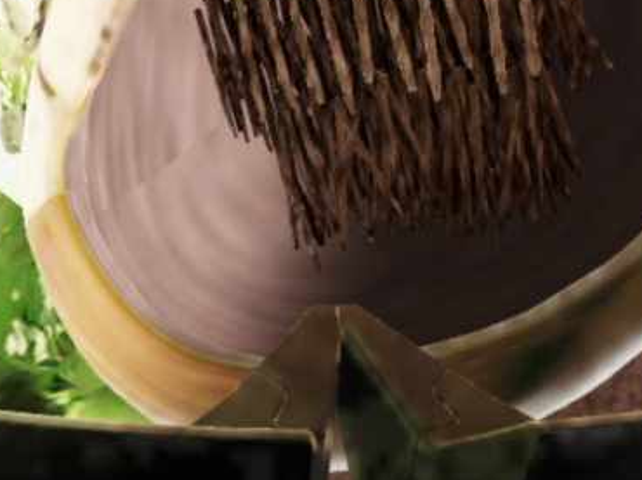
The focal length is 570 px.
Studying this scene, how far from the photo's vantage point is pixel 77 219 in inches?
11.05

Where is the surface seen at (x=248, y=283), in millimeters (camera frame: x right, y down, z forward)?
(-55, 33, 432)

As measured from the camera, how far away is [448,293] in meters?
0.370

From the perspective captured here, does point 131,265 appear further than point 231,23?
Yes

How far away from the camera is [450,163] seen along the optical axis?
1.024ft

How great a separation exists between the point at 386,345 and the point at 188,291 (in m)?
0.366

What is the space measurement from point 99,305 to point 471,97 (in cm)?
22.4

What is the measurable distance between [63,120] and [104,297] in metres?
0.094

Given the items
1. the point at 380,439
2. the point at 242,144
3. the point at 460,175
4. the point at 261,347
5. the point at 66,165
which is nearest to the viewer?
the point at 380,439

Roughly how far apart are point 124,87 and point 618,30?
1.064 ft

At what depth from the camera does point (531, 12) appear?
0.852 feet

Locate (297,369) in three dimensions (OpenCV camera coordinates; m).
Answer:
(-0.003, 0.017, 0.074)

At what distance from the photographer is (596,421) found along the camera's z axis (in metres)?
0.036

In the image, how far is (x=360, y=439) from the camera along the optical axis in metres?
0.082

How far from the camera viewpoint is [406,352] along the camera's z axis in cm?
8.1

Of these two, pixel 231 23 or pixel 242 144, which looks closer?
pixel 231 23

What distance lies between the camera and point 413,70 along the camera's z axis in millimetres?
299
